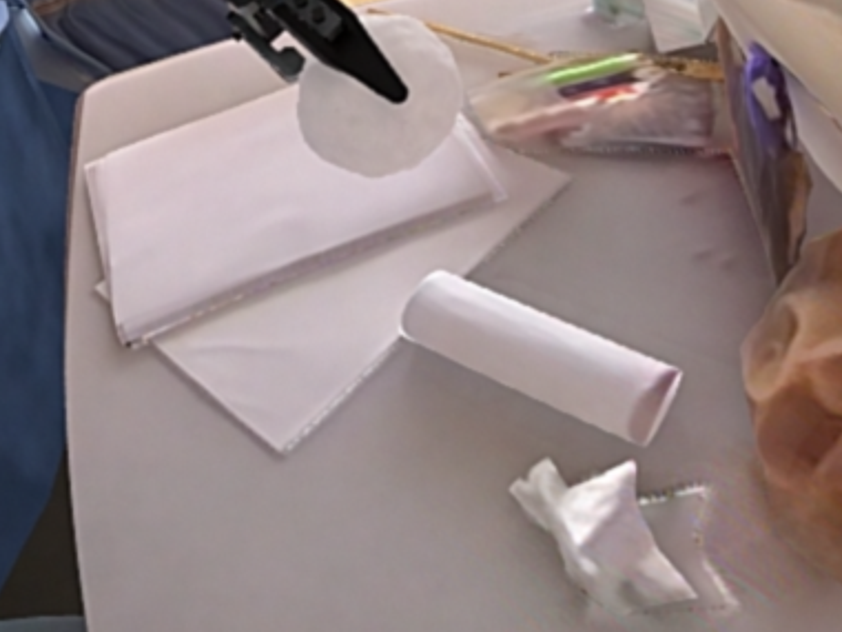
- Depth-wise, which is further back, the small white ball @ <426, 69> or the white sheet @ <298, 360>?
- the white sheet
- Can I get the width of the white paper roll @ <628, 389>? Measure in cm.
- 3.9 centimetres
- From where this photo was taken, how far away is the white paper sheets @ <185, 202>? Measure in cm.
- 46.1 centimetres
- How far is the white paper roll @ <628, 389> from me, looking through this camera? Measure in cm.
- 33.3 centimetres
